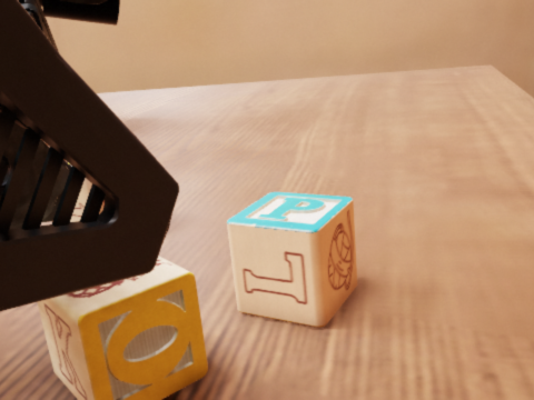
Operator: would the blue topped letter cube at (285, 265) be more than 2.1cm across
Robot: Yes
Operator: depth from camera for the blue topped letter cube at (285, 265)
A rough figure will do. Reply in plain English.
Robot: Looking through the camera, the blue topped letter cube at (285, 265) is about 16cm away.
